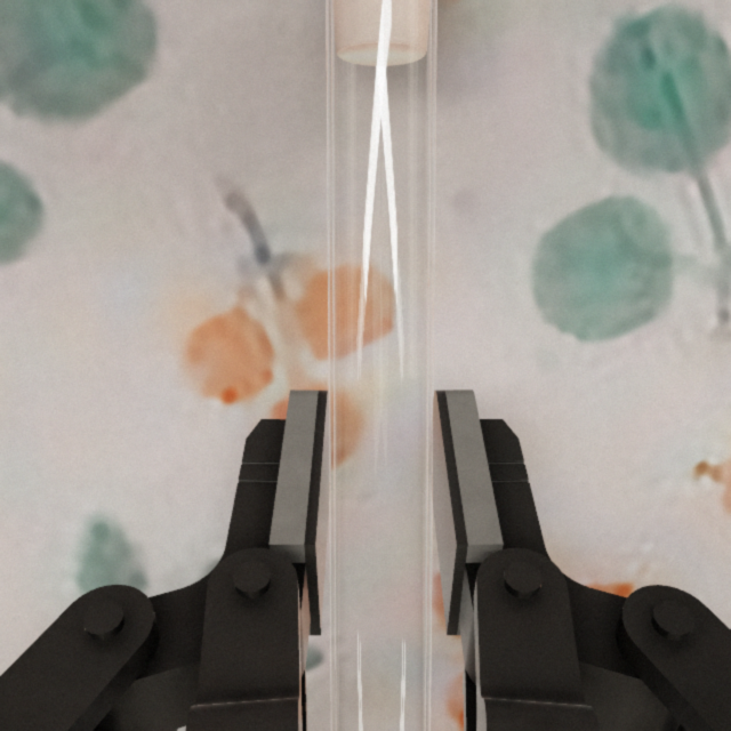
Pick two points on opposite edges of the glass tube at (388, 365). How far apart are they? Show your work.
Physical size ≈ 1.9 cm
Edges: (328, 365), (433, 365)
Size in the image = 433 - 328 = 105 px
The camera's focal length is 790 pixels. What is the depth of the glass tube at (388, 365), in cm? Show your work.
Distance = focal length * physical size / size in the image = 790 * 1.9 / 105 = 14.3 cm
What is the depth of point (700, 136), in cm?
16.8
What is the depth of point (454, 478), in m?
0.122
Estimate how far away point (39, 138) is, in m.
0.165
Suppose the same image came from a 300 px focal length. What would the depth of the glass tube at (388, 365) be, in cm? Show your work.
Distance = focal length * physical size / size in the image = 300 * 1.9 / 105 = 5.4 cm
